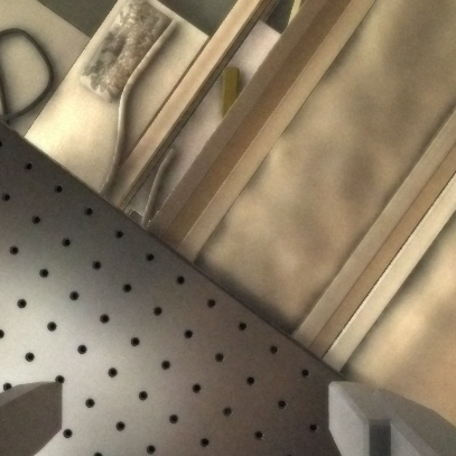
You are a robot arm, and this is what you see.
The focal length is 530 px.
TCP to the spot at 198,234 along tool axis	199 mm.
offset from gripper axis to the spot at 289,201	Right 42 mm and up 89 mm.
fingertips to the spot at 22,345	236 mm.
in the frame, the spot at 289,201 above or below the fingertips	Above.
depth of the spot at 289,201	358 mm.
